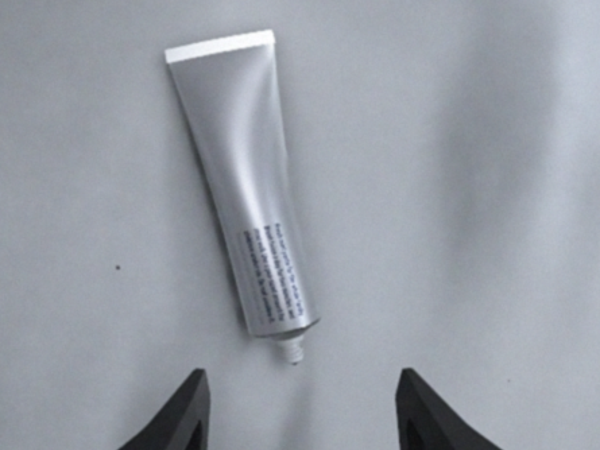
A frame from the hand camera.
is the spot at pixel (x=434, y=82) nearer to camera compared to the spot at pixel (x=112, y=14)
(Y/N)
N
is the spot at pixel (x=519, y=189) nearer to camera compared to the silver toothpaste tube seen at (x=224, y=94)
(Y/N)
N
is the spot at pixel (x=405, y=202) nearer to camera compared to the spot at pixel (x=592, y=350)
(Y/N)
Y
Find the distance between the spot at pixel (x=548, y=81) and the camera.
0.243 m
